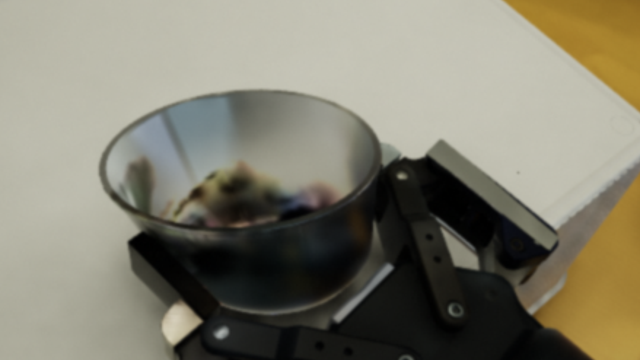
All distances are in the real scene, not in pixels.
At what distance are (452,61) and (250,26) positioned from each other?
11.1cm

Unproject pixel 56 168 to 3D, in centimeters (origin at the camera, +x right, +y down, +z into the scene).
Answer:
(-11.4, -0.5, 30.0)

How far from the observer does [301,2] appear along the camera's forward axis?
381 mm

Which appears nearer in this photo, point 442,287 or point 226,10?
point 442,287

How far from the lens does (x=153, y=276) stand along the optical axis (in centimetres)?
22.0

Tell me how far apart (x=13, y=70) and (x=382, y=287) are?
21.6 centimetres

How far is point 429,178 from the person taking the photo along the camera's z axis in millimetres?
255

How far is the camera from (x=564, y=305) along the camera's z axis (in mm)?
463

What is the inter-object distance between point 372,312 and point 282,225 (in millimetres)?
44

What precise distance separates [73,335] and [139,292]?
28mm

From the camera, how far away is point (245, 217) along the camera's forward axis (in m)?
0.282

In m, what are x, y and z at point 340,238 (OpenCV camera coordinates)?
(0.007, 0.019, 0.218)

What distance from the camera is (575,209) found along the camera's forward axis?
0.317 metres

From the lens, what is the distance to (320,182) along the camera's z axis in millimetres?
272

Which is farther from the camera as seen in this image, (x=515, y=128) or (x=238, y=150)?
(x=515, y=128)

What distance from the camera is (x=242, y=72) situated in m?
0.344

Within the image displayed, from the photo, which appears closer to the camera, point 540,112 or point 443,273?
point 443,273

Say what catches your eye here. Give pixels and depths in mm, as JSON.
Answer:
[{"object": "shiny cup", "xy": [267, 156], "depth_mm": 270}]
